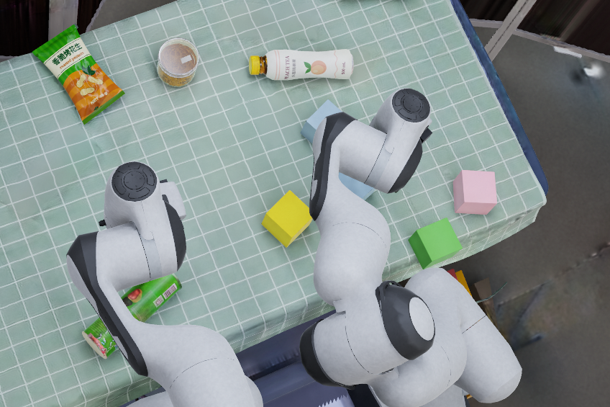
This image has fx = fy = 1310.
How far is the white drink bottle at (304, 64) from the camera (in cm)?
277.5
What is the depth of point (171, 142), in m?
2.69
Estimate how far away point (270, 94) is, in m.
2.77
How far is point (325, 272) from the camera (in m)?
1.99
